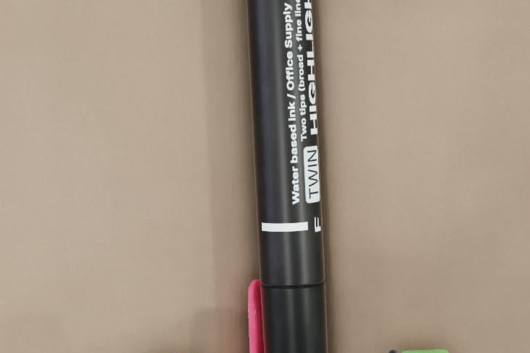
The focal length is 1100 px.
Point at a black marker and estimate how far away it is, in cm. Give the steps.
Pixel: (267, 9)
Endpoints: (250, 101), (316, 97)
Span in pixels = sqrt((316 - 250)**2 + (101 - 97)**2) = 66 px
True span ~ 1.0 cm
Depth = focal length * true span / span in pixels = 1100 * 1.0 / 66 = 16.7 cm
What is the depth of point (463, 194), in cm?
18.3
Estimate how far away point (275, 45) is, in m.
0.171
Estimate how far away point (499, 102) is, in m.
0.181
